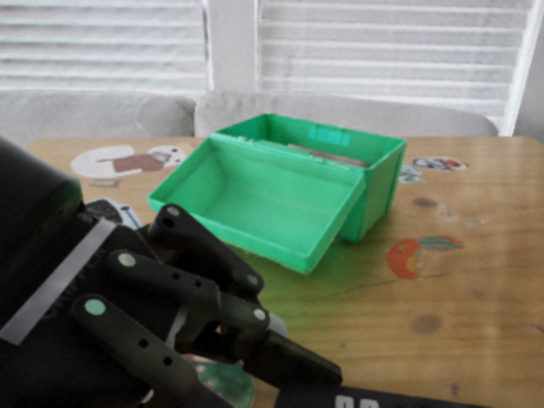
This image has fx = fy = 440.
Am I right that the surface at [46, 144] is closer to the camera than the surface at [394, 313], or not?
no
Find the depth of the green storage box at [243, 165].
about 35.1 centimeters
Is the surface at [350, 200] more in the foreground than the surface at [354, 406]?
no
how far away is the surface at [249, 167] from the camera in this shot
about 34.9 centimeters
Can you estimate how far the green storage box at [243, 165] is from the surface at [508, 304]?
about 20.8 centimeters
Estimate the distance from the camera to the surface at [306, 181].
about 32.1 centimeters
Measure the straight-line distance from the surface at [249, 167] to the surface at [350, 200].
about 9.9 centimeters
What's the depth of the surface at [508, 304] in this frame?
about 26.6 centimeters
